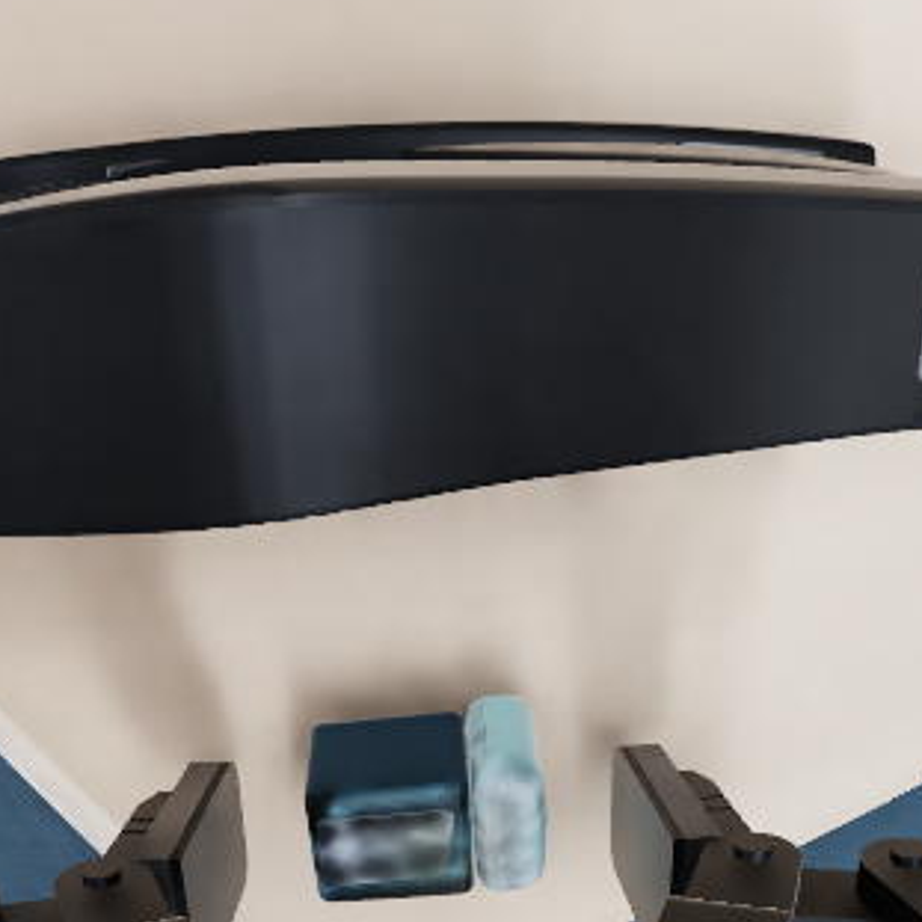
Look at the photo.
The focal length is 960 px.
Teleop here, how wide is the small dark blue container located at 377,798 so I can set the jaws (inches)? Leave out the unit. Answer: 1.0
